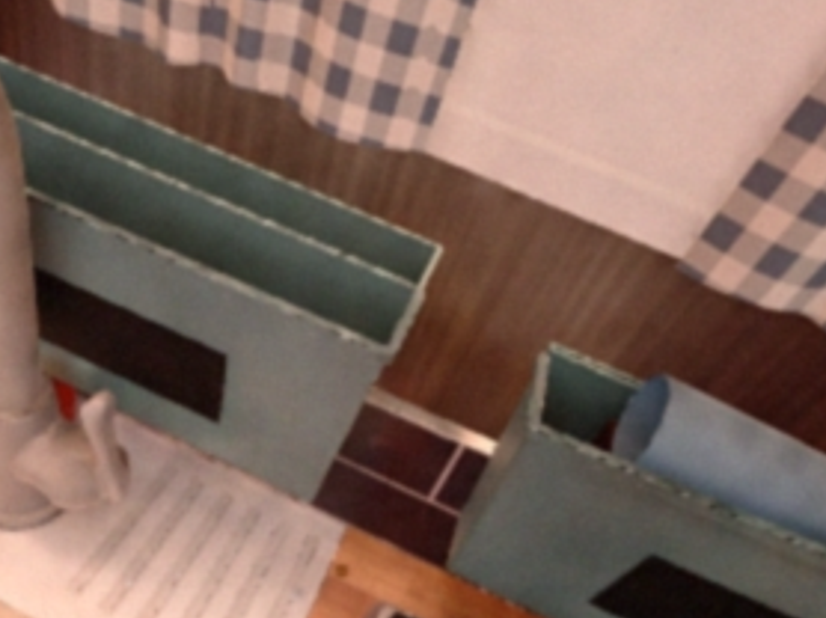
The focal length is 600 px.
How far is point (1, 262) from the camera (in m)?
0.206
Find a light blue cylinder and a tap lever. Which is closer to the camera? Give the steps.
Light blue cylinder: pixel (714, 441), depth ≈ 19.2 cm
Tap lever: pixel (66, 467), depth ≈ 26.0 cm
Comparison: 19.2 < 26.0
Answer: light blue cylinder
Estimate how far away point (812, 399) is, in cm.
36.0
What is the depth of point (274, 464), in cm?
27.6
